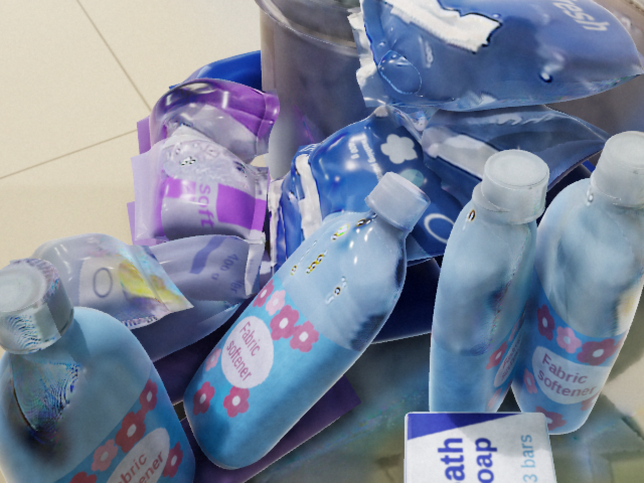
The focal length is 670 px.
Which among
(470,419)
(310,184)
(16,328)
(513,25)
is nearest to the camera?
(16,328)

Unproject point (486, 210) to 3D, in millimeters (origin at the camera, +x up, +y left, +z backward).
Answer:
(14, -76, -309)

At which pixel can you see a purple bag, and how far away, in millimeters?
[236, 129], 492 millimeters

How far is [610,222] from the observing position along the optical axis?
312mm

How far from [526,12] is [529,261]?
0.132 metres

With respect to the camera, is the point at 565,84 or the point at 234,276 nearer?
the point at 565,84

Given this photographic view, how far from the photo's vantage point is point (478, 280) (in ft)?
1.039

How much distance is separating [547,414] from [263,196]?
239 mm

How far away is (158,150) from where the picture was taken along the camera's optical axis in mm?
491

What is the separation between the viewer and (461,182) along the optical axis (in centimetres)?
39.9

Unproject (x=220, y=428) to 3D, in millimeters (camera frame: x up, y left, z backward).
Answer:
(-110, 60, -397)

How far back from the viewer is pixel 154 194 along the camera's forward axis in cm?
46.3

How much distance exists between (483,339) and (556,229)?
67mm

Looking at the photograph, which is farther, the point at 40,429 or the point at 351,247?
the point at 351,247

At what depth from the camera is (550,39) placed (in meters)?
0.354

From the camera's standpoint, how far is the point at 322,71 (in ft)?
1.666

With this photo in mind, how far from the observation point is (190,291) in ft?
1.325

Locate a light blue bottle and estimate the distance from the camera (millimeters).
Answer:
[360,294], 359 millimeters

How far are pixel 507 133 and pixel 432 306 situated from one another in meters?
0.137
